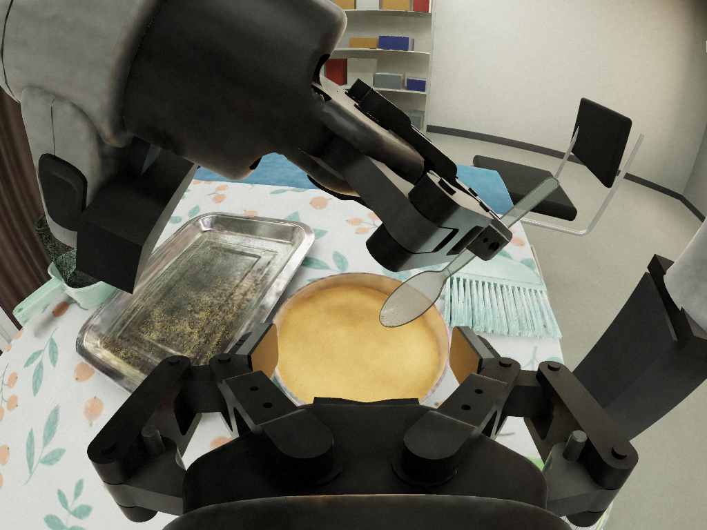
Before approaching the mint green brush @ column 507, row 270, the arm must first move 15.8 cm right and 0.1 cm up.
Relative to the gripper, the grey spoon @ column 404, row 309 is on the right.
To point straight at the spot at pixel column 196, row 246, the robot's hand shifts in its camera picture up.
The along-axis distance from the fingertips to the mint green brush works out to 16.7 cm.
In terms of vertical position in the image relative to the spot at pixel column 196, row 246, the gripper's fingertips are further down.
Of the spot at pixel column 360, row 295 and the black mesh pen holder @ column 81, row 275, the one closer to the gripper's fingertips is the spot at pixel column 360, row 295.
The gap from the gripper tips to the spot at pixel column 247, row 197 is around 36.7 cm.
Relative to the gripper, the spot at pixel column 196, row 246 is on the left.
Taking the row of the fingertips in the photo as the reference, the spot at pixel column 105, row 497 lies below it.
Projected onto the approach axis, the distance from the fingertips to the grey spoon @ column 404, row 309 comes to 4.4 cm.
